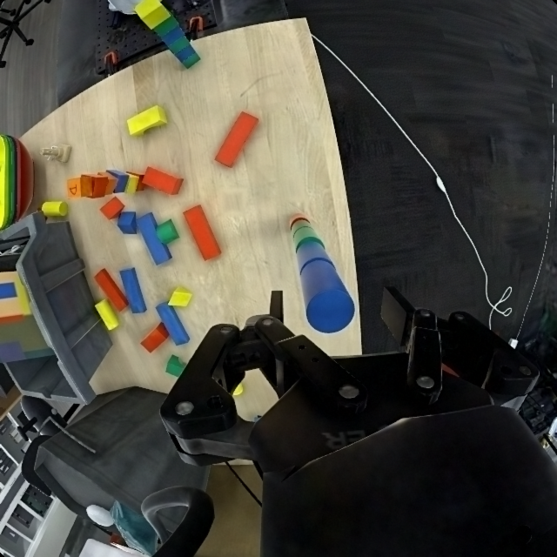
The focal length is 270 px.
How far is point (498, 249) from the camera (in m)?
1.309
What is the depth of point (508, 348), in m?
0.083
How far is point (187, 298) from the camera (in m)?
0.478
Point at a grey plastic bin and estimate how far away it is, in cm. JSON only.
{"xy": [55, 284], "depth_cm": 36.5}
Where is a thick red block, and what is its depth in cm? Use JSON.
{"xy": [157, 174], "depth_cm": 37.9}
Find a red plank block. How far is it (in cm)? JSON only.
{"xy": [197, 215], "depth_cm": 41.6}
